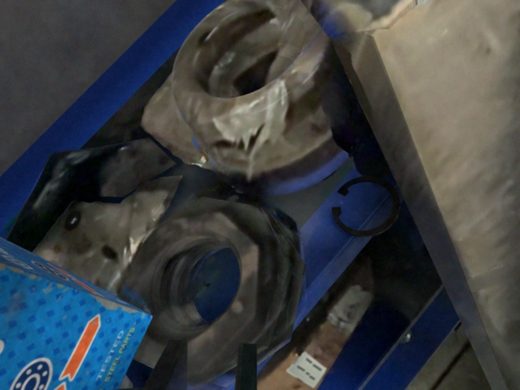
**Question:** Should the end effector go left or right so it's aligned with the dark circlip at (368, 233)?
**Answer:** right

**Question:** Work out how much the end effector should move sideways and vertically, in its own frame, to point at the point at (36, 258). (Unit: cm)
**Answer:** left: 11.1 centimetres and up: 2.1 centimetres

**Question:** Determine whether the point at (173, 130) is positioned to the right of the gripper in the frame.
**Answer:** no

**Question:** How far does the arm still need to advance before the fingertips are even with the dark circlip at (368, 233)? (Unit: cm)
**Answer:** ~12.1 centimetres

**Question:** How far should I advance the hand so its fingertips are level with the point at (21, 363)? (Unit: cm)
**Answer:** ~2.7 centimetres

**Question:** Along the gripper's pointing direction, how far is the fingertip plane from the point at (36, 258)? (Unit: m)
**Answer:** ~0.085 metres

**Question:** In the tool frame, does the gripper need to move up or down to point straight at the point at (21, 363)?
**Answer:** down

